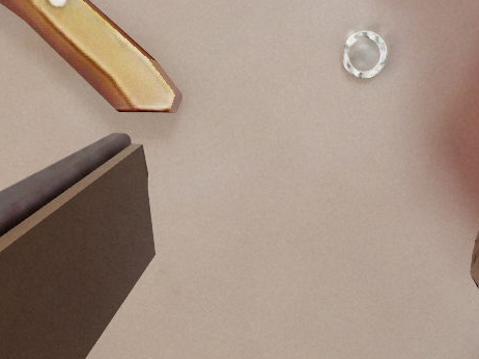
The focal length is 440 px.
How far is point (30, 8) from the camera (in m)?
0.203
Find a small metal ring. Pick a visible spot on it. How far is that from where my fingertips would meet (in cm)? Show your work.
Where the fingertips would meet: pixel (314, 209), depth ≈ 8.8 cm
Small metal ring: pixel (344, 50), depth ≈ 21.5 cm
Ahead = object depth - fingertip depth = 21.5 - 8.8 = 12.7 cm
Right of the fingertips ≈ 1.9 cm
Down from the fingertips ≈ -8.2 cm
Total distance = √(ahead² + right² + down²) = √(12.7² + 1.9² + (-8.2)²) = 15.2 cm
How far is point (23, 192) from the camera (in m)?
0.055
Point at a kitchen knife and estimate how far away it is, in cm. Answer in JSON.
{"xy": [128, 88], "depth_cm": 21.1}
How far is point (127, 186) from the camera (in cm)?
7.6
